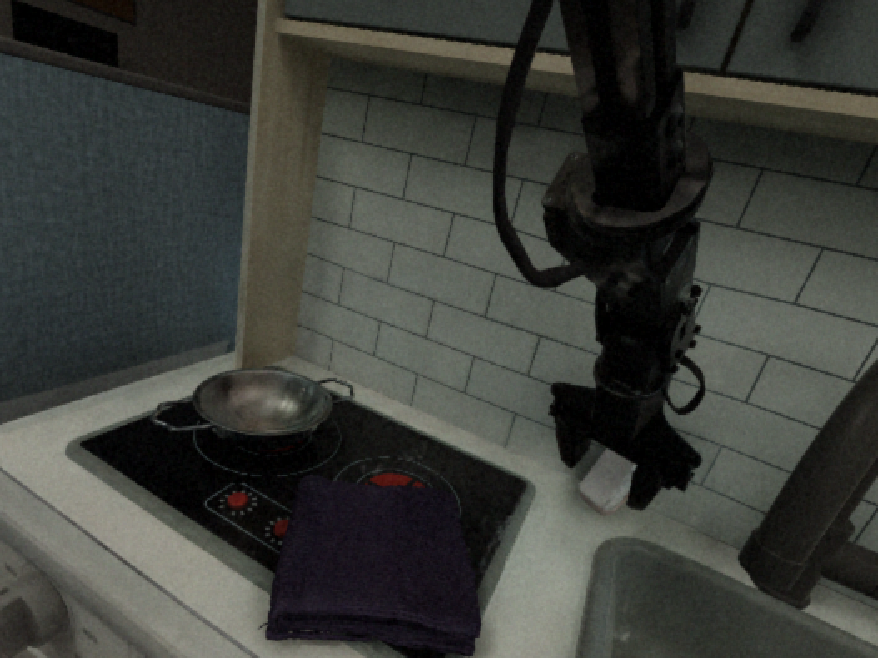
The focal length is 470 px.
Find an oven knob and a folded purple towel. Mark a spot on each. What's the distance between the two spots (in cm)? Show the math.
Oven knob: pixel (20, 623), depth ≈ 25.9 cm
Folded purple towel: pixel (402, 563), depth ≈ 24.8 cm
Gap across the image ≈ 21.4 cm
Depth gap = 25.9 − 24.8 = 1.1 cm
Distance = √(gap across the image² + depth gap²) = √(21.4² + 1.1²) = 21.4 cm
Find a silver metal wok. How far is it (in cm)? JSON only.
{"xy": [259, 397], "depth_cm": 38.8}
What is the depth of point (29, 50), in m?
0.321
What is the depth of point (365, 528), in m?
0.267
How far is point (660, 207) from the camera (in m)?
0.158
